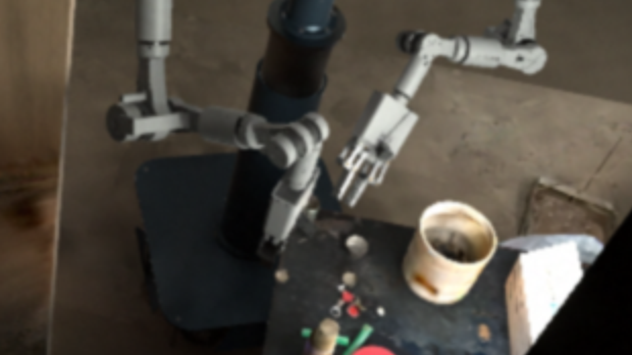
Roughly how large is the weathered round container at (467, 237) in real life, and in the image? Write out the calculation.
Real size: about 19.0 cm
Edge pixels: (424, 299), (470, 207)
Size in pixels = sqrt((470 - 424)^2 + (299 - 207)^2) = 103 px
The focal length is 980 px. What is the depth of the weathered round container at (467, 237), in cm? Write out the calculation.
Distance from the camera = focal length * real size / size in pixels = 980 * 19.0 / 103 = 180.8 cm
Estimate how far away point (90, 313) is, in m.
2.556
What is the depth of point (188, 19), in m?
3.380
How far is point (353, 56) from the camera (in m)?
3.413
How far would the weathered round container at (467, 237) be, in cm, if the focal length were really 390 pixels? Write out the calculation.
Distance from the camera = focal length * real size / size in pixels = 390 * 19.0 / 103 = 71.9 cm
